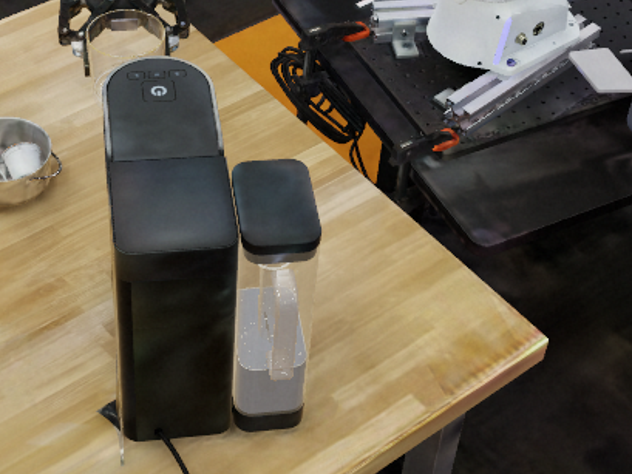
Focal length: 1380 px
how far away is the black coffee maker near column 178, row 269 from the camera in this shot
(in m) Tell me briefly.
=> Close to 1.34 m.
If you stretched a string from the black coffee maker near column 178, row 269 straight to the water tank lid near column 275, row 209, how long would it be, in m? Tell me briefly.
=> Around 0.11 m.
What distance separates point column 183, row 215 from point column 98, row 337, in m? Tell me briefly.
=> ~0.34 m
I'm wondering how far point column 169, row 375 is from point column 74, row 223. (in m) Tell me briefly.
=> Just about 0.37 m.
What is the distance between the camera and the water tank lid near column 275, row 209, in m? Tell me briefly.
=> Maybe 1.36 m.
